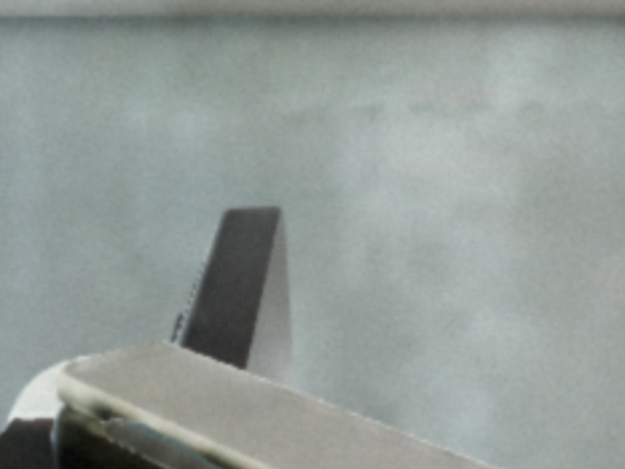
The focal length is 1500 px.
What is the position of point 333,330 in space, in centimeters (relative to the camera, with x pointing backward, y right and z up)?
(-47.9, 0.7, -3.1)

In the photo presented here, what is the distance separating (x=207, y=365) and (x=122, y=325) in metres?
0.37

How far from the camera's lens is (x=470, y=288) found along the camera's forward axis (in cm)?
48.3

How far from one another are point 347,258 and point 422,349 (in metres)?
0.04

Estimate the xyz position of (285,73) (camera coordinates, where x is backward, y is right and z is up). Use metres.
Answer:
(-0.488, -0.009, 0.052)

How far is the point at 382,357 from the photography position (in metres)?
0.48

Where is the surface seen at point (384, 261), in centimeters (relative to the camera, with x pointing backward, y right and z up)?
(-48.2, 2.3, -0.9)

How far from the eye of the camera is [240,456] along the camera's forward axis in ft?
0.29

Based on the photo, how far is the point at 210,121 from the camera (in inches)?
19.08

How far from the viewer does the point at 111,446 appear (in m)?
0.11

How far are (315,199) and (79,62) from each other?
8.7cm

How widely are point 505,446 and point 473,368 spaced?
0.03 m

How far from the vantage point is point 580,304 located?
0.48m

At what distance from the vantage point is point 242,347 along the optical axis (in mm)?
124

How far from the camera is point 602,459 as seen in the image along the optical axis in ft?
1.57

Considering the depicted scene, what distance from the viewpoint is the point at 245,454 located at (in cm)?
9.0

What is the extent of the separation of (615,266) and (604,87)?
6.0 centimetres

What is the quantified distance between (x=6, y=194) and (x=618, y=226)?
0.645 feet
